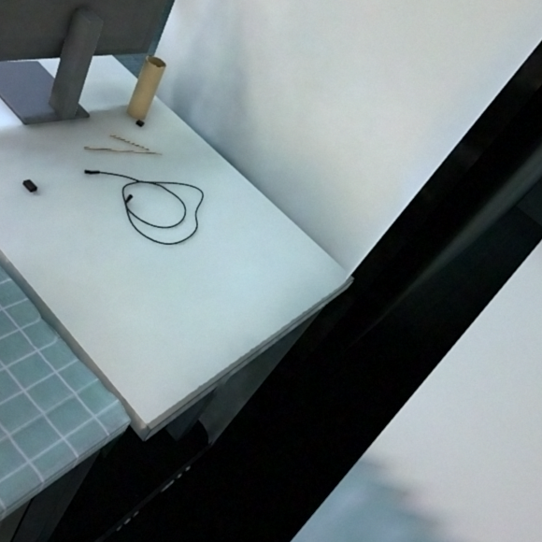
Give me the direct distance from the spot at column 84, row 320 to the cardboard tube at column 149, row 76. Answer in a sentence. The distance is about 60.1cm.
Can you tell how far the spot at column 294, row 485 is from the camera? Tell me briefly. Maybe 170.2cm.
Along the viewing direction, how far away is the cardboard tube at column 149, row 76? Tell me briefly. Roughly 116.4cm.
